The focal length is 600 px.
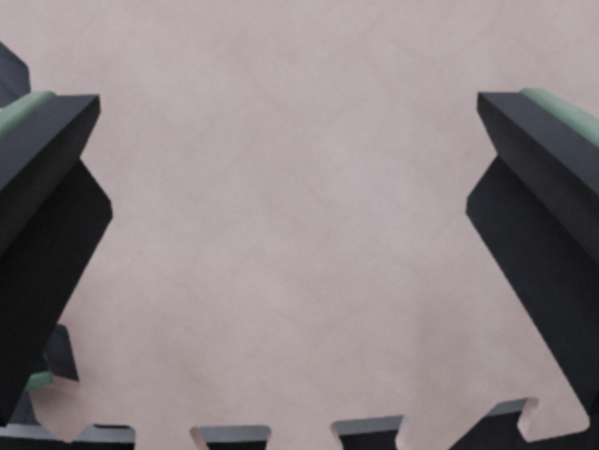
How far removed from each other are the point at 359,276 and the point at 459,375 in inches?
1.98

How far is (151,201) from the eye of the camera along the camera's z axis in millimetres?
171

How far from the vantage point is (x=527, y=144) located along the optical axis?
7.3 centimetres

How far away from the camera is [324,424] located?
0.640ft

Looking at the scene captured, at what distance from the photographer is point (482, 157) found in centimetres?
16.9

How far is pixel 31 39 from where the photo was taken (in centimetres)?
15.6

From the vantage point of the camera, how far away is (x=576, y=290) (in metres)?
0.065

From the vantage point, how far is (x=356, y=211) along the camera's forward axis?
0.568 feet

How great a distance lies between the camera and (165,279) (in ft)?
0.585

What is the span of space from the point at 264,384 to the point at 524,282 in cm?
12.9

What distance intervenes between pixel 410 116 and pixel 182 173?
6.6 cm

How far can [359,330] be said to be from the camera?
185 mm

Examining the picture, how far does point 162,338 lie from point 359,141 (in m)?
0.086

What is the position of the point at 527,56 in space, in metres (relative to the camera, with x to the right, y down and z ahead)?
(0.066, -0.047, 0.160)

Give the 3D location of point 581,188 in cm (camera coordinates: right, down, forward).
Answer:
(3.0, -0.3, 5.9)

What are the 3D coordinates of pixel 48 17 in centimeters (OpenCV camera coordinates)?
(-7.2, -5.7, 15.4)
